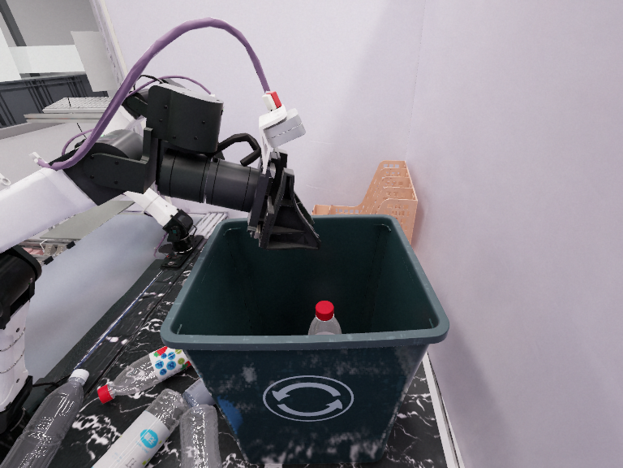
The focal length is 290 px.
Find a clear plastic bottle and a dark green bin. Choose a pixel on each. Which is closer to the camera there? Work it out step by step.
Clear plastic bottle: at (36, 437), depth ≈ 49.5 cm
Dark green bin: at (343, 401), depth ≈ 38.3 cm
Depths: 38.3 < 49.5
Closer: dark green bin
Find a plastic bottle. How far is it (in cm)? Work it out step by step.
Location: (204, 447)
Edges: (180, 436), (218, 435)
Span in the image = √((218 - 180)² + (436 - 435)²) = 38 px
True span ≈ 6.2 cm
Distance from the camera = focal length · true span / span in the image = 290 · 6.2 / 38 = 47.3 cm
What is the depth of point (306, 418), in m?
0.407
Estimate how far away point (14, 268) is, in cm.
39.0
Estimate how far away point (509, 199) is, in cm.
42.2
